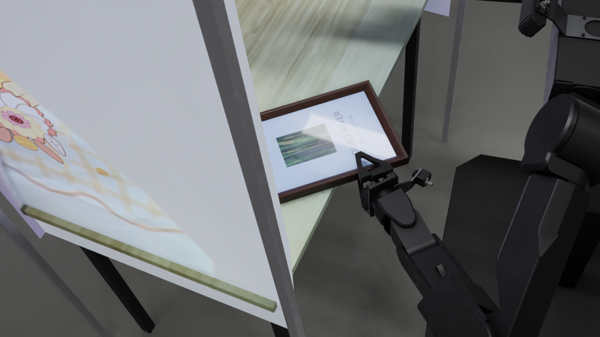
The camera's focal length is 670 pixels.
**How far is the spot at (305, 192) to the spot at (458, 280) in centimetres? A rough figure will do.**
38

**For this image, determine the depth of the spot at (458, 280). Report lengths in centimetres. A rough figure will do.**
110

**Can you estimate how far the spot at (574, 299) is from the spot at (568, 307) in centimetres? A rough figure will do.**
3

**The spot at (574, 299) is how far from the camera in centimetres? A rough figure will do.**
170

**What's the depth of the spot at (305, 192) in this frame in centimetres? A rough figure will do.**
135

